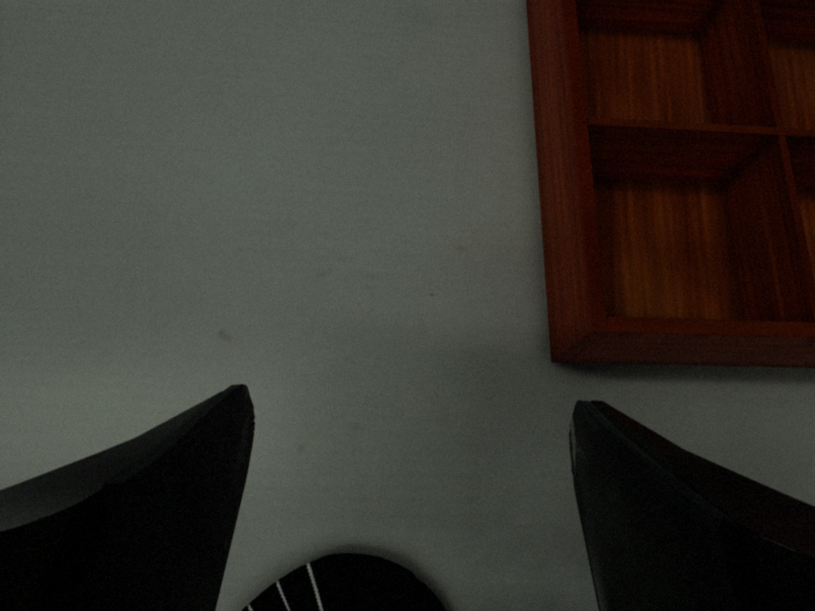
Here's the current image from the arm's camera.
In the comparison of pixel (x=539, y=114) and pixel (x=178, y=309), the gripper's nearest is pixel (x=178, y=309).
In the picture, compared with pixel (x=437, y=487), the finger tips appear higher.
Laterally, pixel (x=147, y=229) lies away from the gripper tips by 11.5cm to the left.
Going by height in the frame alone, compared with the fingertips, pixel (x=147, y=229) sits higher.
